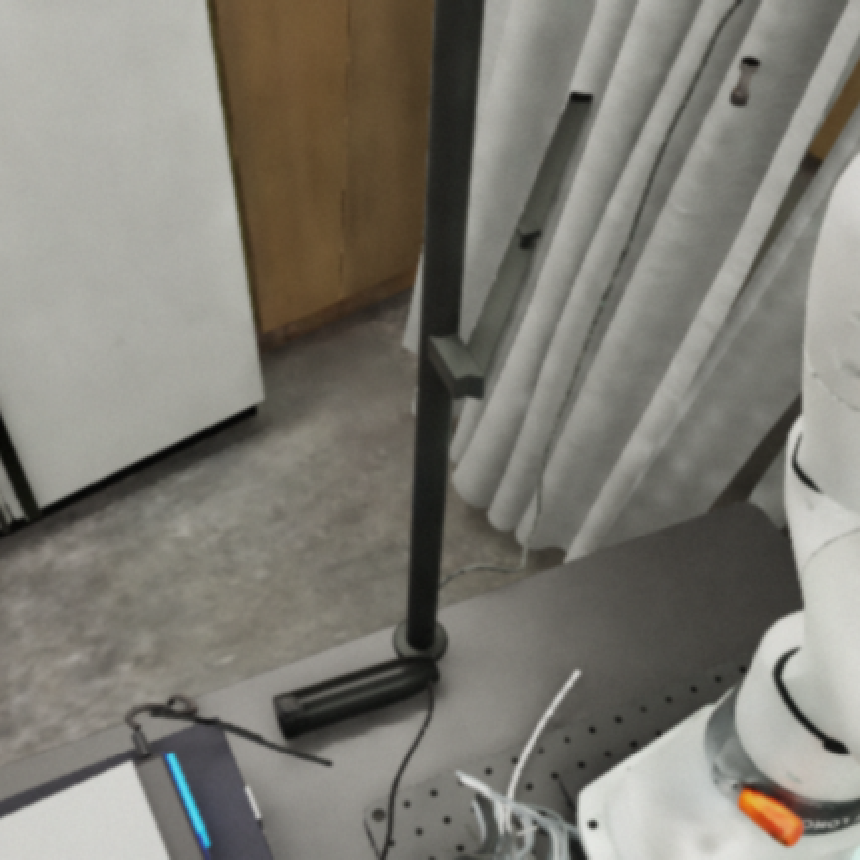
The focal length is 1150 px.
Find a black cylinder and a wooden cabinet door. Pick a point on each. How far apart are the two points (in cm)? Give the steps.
Black cylinder: at (381, 683), depth: about 102.2 cm
Wooden cabinet door: at (305, 52), depth: about 194.5 cm
Difference across the image: about 86.6 cm
Depth difference = 194.5 - 102.2 = 92.3 cm
Straight-line distance = sqrt(difference across the image^2 + depth difference^2) = sqrt(86.6^2 + 92.3^2) = 126.6 cm
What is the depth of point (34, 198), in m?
1.69
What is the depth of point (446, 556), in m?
2.11
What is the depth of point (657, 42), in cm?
120.8
